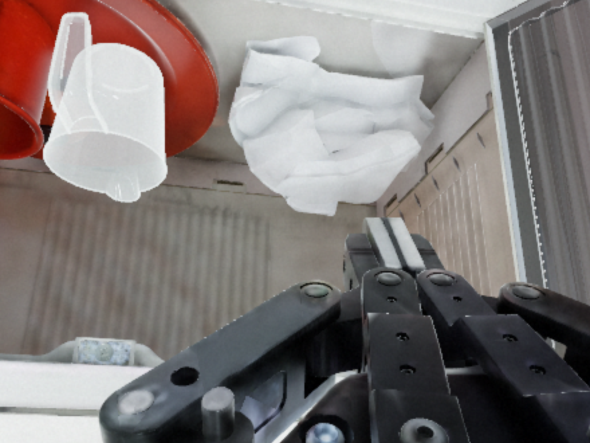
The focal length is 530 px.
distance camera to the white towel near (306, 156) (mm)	381
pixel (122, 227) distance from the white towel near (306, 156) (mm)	229
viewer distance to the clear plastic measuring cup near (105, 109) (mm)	347
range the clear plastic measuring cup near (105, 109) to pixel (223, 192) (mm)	212
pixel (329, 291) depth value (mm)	119
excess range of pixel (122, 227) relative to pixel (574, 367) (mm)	408
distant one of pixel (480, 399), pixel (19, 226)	pixel (19, 226)
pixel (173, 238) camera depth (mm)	525
